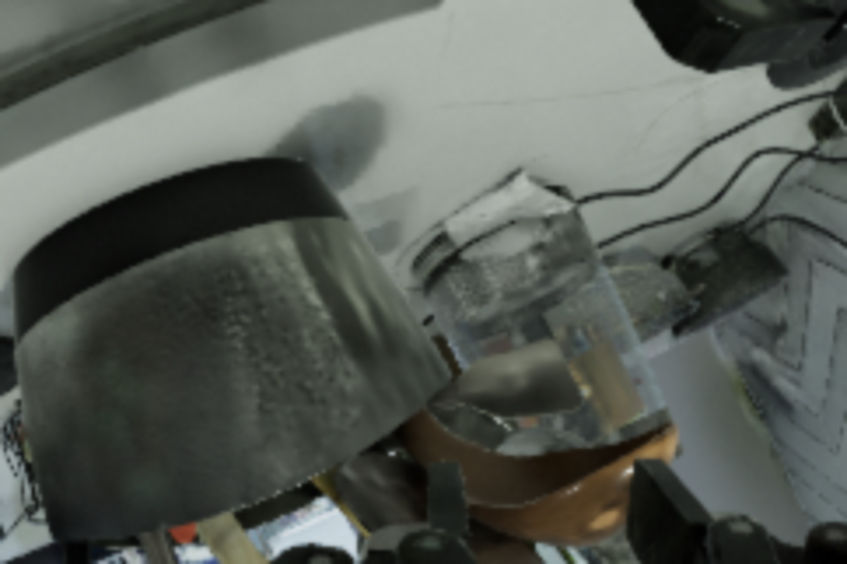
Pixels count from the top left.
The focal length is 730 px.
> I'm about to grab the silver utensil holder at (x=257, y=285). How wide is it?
18.6cm, roughly.
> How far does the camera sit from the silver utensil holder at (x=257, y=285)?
Close to 31.0cm.
